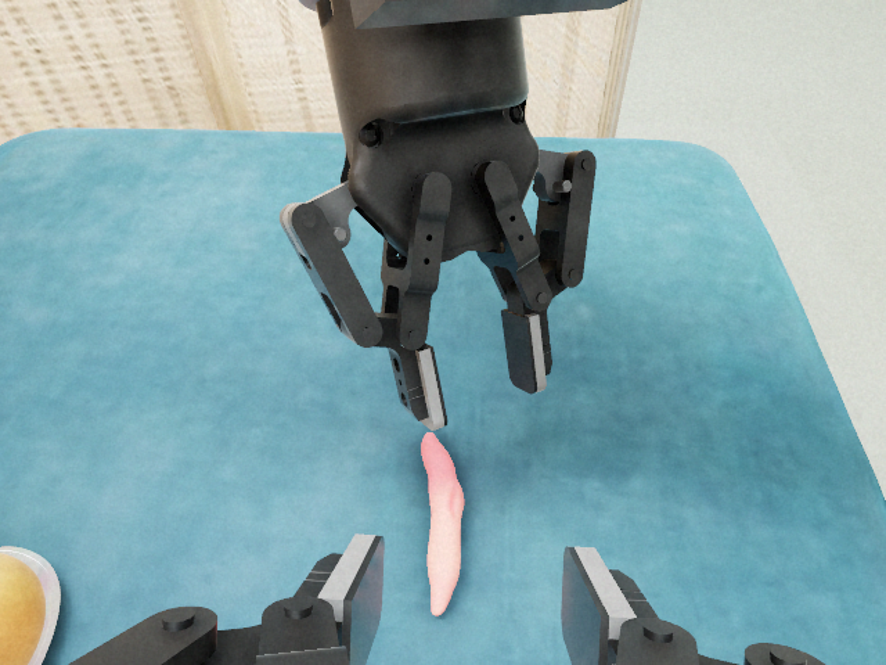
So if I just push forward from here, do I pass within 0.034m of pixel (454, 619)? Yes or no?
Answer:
no
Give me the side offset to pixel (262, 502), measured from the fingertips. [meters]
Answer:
left 0.114m
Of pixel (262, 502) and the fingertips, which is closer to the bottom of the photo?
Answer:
the fingertips
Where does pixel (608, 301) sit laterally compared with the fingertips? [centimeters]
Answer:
right 9.6cm
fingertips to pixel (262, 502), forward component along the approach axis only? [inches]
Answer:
6.8in
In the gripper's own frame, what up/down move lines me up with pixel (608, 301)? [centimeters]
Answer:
up 8.0cm
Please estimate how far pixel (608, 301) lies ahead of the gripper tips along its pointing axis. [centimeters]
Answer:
27.9cm
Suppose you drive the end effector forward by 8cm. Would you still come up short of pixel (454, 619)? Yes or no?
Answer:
yes
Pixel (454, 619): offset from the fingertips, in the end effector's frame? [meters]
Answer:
left 0.008m, down 0.077m, forward 0.136m
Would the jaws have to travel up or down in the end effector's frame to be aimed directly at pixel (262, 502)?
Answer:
down
